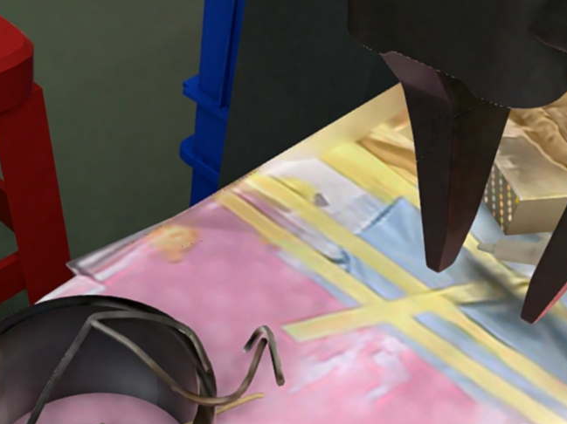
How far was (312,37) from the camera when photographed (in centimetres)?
74.2

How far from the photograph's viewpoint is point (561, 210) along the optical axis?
1.560 feet

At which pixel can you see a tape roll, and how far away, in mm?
[114, 354], 369 mm

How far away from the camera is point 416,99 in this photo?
0.283 m

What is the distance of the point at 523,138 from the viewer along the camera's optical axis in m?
0.496

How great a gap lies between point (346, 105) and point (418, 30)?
0.531m

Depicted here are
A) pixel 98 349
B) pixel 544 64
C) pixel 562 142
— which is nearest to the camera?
pixel 544 64

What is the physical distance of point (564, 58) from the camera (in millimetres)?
196

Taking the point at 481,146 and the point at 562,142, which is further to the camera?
the point at 562,142

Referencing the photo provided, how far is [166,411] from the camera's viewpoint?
379 millimetres

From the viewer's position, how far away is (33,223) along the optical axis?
3.579ft

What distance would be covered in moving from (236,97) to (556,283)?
0.587m

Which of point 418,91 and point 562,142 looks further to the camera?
point 562,142

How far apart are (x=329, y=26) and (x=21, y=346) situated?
1.394 ft

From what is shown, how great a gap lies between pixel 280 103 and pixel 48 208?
38.7 cm

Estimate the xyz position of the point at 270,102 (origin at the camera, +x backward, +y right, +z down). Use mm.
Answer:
(-810, -10, -82)

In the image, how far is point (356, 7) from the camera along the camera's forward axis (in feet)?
0.695

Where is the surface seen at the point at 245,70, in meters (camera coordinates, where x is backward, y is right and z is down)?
(-0.826, -0.029, -0.108)
